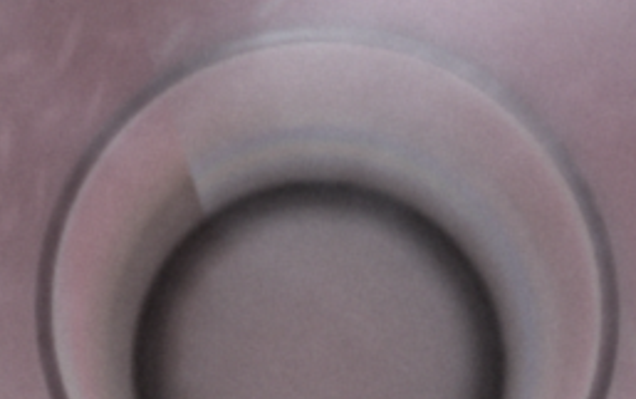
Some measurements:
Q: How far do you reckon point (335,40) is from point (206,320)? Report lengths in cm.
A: roughly 5.2 centimetres
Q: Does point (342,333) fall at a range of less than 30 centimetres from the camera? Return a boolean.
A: true
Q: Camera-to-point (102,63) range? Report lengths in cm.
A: roughly 13.0 centimetres
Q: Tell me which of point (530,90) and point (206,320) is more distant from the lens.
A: point (206,320)
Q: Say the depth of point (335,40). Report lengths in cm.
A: roughly 14.6 centimetres
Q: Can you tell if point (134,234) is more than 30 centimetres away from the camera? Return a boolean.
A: false
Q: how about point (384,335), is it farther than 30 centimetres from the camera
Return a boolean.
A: false
